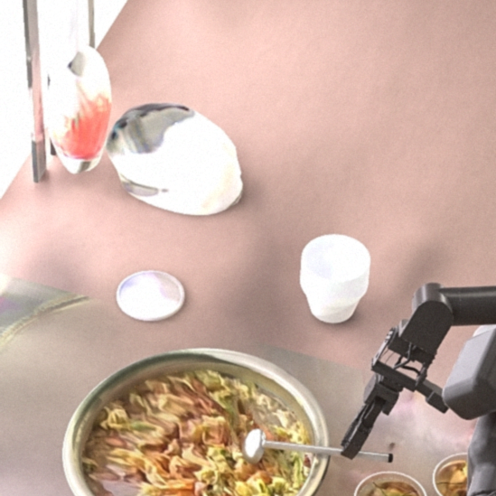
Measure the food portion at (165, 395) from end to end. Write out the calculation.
Actual size ≈ 15.0 cm
Edge pixels: (123, 414), (190, 385)
Apparent size = √((190 − 123)² + (414 − 385)²) = 73 px
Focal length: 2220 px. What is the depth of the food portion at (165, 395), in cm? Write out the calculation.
Depth = focal length × actual size / apparent size = 2220 × 15.0 / 73 = 456.2 cm
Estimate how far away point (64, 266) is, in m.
4.918
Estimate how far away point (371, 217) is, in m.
5.087
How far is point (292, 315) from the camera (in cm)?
485.1
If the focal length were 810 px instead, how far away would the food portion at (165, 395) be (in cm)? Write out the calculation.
Depth = focal length × actual size / apparent size = 810 × 15.0 / 73 = 166.4 cm
